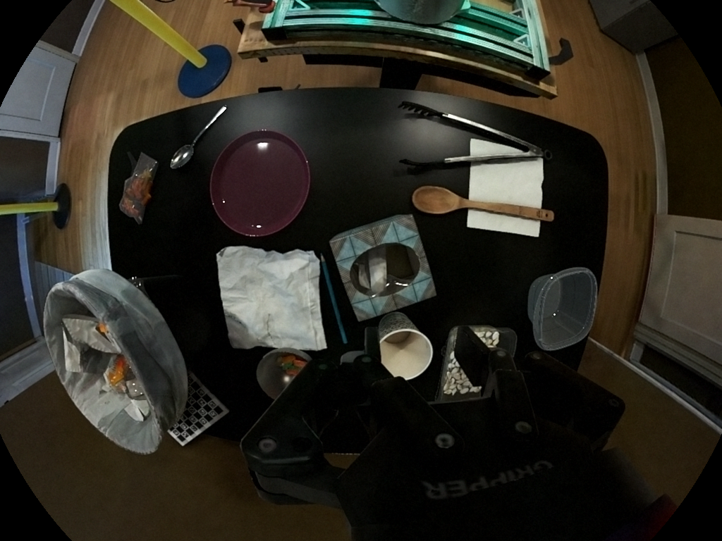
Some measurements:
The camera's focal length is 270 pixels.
What's the distance to the patterned tissue box at 403,259 from the camera position? In inches, please. Tell me briefly. Answer: 18.6 inches, roughly.
Can you tell how far the white paper towel at 496,184 is from the camera? In inches, please. Tell me briefly. Answer: Maybe 17.5 inches.
Give me the depth of the wooden spoon at 438,201. In inches, please. Answer in a sentence. Answer: It's roughly 17.6 inches from the lens.
How much distance lies between the wooden spoon at 438,201 and the crumpled cloth at 254,301, point to point? In inches, please. Answer in a sentence. Answer: The distance is about 15.0 inches.
